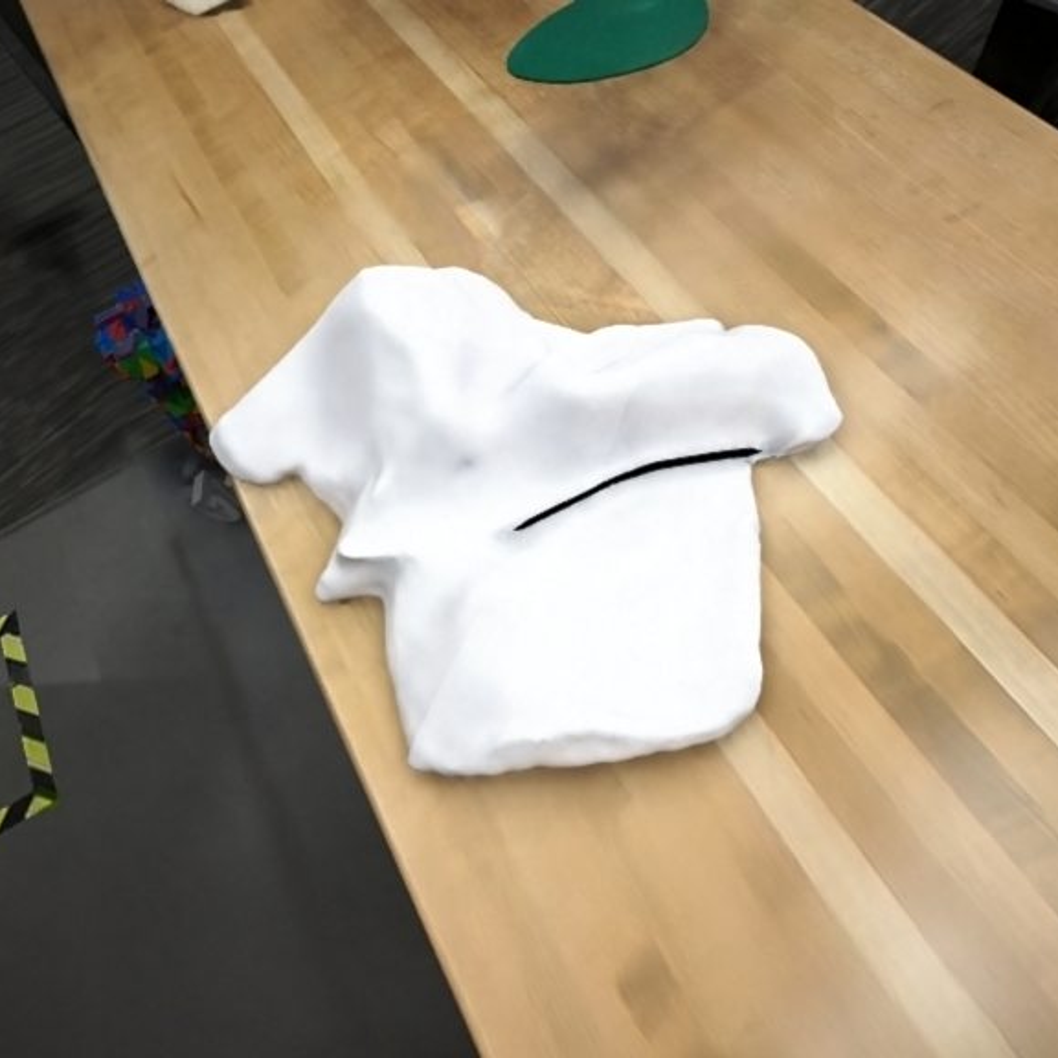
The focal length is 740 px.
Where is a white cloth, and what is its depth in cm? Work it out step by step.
Position in the image: (458, 487)
Edge pixels: (459, 775), (545, 323)
Size in pixels = √((545 − 459)² + (775 − 323)²) = 460 px
Physical size ≈ 27.0 cm
Distance = focal length × physical size ÷ size in pixels = 740 × 27.0 ÷ 460 = 43.4 cm
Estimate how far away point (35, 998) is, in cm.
139.3
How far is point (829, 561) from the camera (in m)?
0.41
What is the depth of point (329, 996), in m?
1.29
